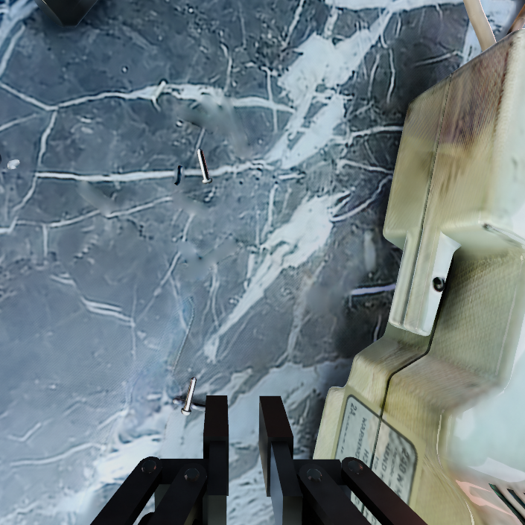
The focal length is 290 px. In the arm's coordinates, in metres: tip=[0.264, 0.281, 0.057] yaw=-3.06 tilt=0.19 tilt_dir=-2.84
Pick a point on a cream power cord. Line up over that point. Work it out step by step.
Cream power cord: at (473, 13)
Going straight down, the gripper lands at: (218, 352)
Offset right in the picture ≈ 0.118 m
Offset up in the picture ≈ 0.162 m
Picture right, in the arm's axes = (cos(yaw), sin(yaw)) = (cos(-3.06), sin(-3.06)) = (-0.997, -0.082)
Picture up, in the arm's axes = (-sin(yaw), cos(yaw)) = (0.082, -0.997)
Move = offset right * picture right + offset up * picture up = 0.118 * (-0.997, -0.082) + 0.162 * (0.082, -0.997) = (-0.104, -0.171) m
Target = tip + move = (0.264, 0.281) + (-0.104, -0.171) = (0.160, 0.110) m
Distance to move = sqrt((-0.104)^2 + (-0.171)^2) = 0.200 m
Lined up to begin with (within 0.02 m)? 0.200 >= 0.02, so no
